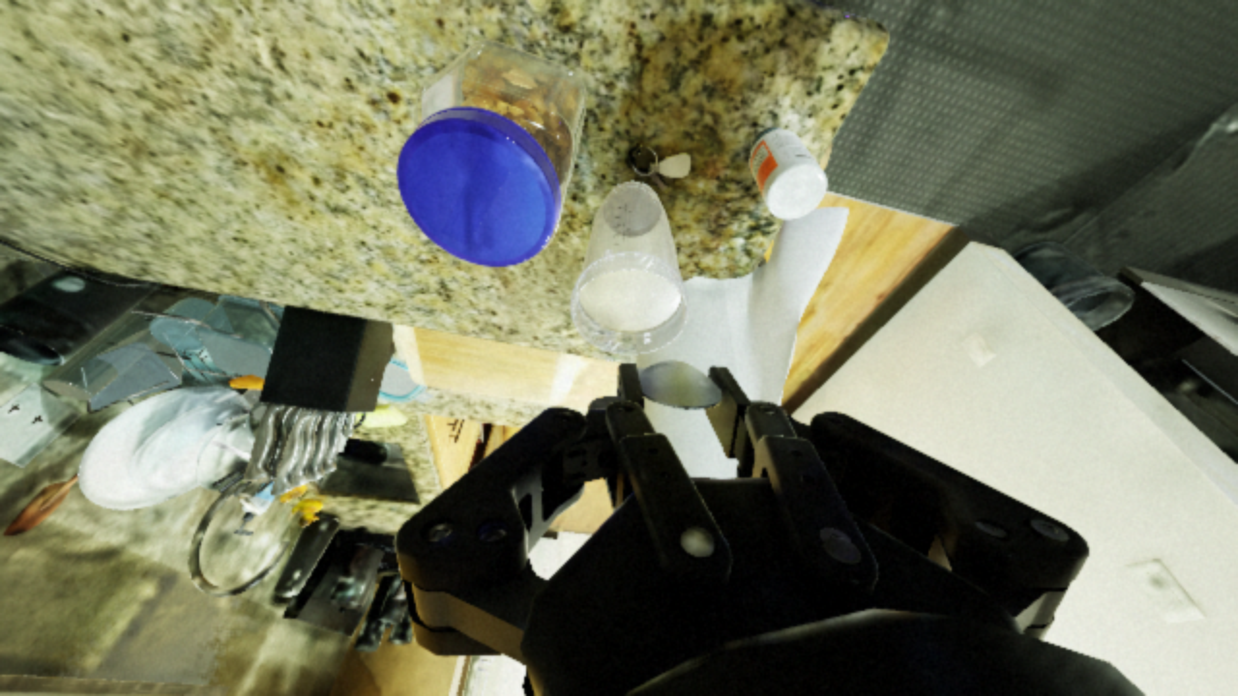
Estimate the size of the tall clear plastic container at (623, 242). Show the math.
Actual span ≈ 16.4 cm
Opposite edges: (601, 203), (643, 353)
Span in pixels = √((643 − 601)² + (353 − 203)²) = 156 px
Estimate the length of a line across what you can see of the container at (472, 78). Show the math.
Actual span ≈ 11.7 cm
Opposite edges: (451, 61), (572, 170)
Span in pixels = √((572 − 451)² + (170 − 61)²) = 163 px
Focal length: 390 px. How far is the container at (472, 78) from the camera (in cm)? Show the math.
Depth = focal length × actual span ÷ span in pixels = 390 × 11.7 ÷ 163 = 28.0 cm
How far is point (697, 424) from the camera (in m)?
0.403
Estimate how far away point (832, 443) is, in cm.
11.4
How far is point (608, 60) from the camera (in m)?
0.364
